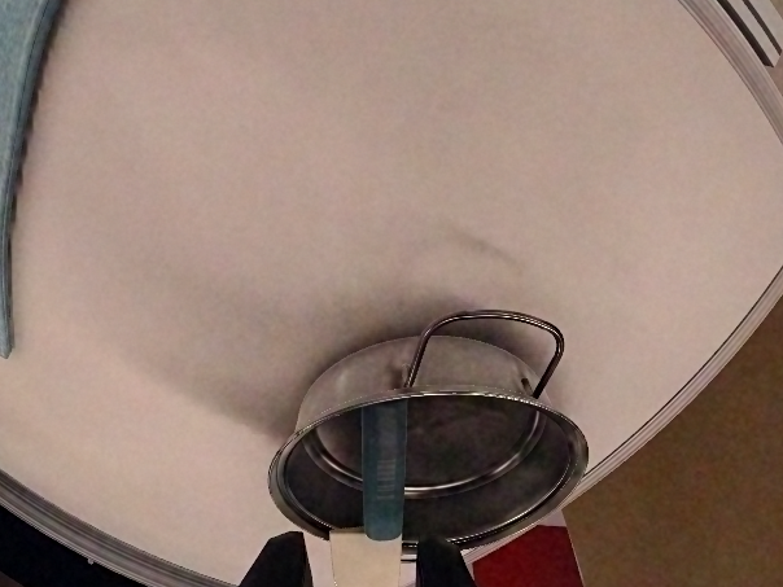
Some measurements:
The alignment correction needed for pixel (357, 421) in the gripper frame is 0 cm to the left and 3 cm up.
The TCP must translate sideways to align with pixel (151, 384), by 8 cm to the left.
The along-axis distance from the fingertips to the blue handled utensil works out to 2 cm.
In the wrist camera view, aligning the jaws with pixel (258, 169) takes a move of 2 cm to the left and 11 cm up.
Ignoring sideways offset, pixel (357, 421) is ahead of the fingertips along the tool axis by 4 cm.
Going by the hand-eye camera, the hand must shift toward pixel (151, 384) up.
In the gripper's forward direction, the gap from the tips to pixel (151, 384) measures 4 cm.
